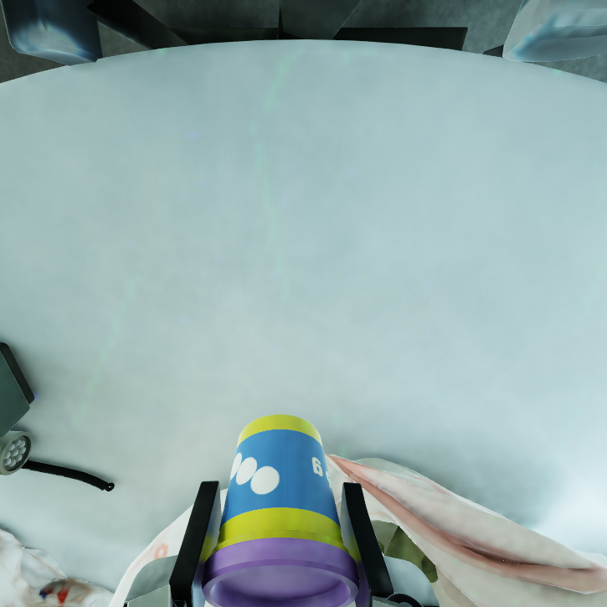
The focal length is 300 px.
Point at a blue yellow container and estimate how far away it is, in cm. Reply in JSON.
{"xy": [288, 462], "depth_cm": 11.1}
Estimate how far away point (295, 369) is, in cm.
17.9
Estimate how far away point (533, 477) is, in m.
0.227
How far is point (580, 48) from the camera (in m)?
0.080
